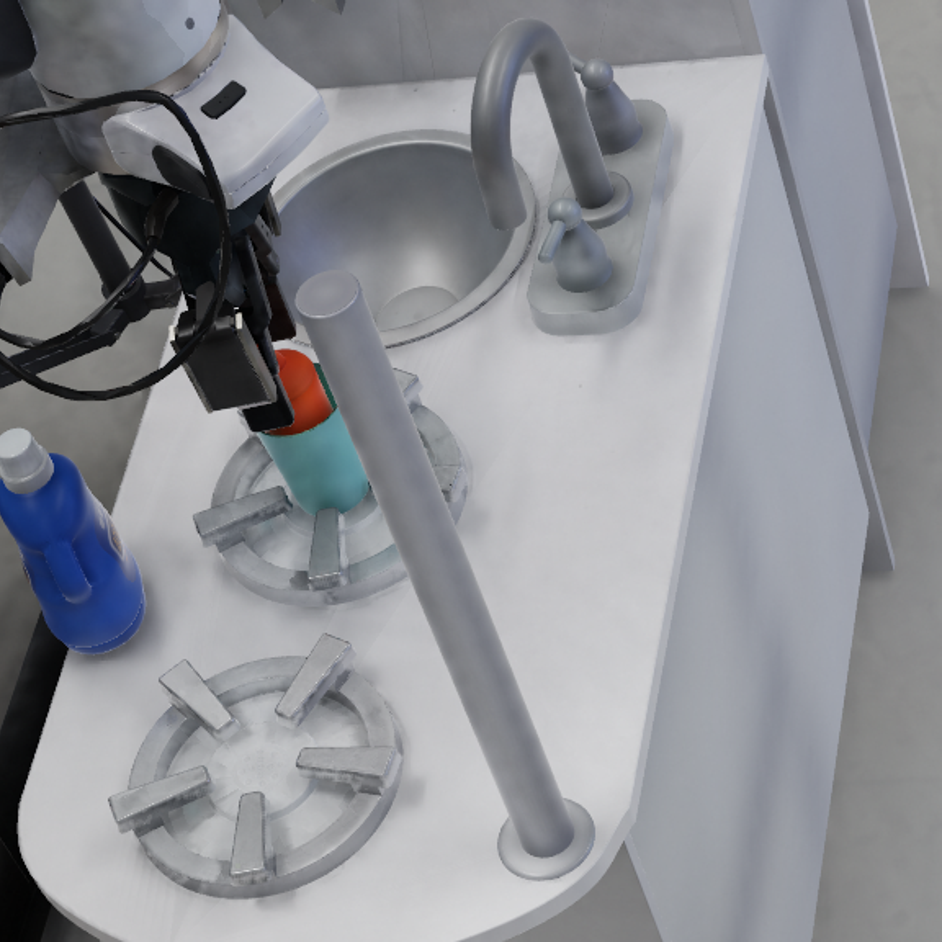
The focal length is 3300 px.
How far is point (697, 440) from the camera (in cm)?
161.5
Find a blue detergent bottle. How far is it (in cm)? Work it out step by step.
Location: (87, 573)
Edge pixels: (26, 576), (119, 534)
Span in the image = √((119 − 26)² + (576 − 534)²) = 102 px
Real span ≈ 5.0 cm
Depth = focal length × real span ÷ span in the image = 3300 × 5.0 ÷ 102 = 161.8 cm
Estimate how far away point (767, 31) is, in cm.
185.1
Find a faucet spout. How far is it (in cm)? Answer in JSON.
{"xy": [484, 125], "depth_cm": 158.3}
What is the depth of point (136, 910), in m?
1.520
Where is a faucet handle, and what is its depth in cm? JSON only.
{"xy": [594, 269], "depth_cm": 167.0}
